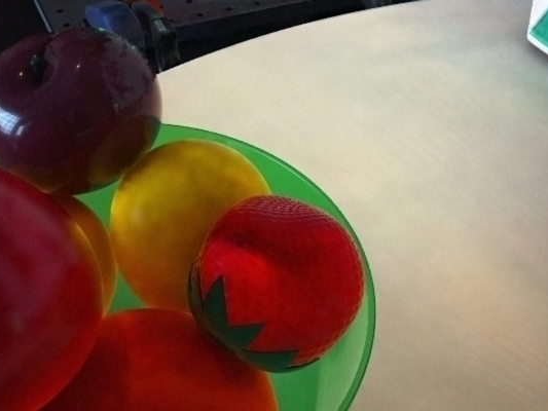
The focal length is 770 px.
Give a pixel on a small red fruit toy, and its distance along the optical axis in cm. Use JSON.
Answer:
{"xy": [259, 271], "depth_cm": 18.5}

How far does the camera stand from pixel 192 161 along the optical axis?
0.22 meters

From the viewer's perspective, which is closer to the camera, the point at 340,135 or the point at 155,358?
the point at 155,358

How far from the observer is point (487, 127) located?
412 mm

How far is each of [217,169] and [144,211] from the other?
0.02 metres

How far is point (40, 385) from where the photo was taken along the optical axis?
0.16 meters

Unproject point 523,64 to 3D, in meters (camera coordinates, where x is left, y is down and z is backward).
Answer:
(-0.151, -0.085, -0.462)

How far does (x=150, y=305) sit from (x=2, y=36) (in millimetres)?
452

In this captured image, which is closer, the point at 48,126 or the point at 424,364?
the point at 48,126

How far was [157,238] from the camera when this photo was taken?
0.22 m

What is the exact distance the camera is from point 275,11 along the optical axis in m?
0.63

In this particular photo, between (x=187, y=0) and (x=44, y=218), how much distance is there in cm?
50.4

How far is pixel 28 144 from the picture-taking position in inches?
8.44

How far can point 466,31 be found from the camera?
0.49m

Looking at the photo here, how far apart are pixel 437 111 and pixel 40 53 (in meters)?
0.26

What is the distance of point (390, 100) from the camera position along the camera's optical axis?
0.43 meters

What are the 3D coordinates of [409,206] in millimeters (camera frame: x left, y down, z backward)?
(-65, 0, -365)

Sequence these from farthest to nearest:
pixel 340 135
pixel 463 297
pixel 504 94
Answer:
pixel 504 94 > pixel 340 135 > pixel 463 297

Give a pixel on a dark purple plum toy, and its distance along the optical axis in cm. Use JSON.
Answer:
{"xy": [52, 85], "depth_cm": 21.3}
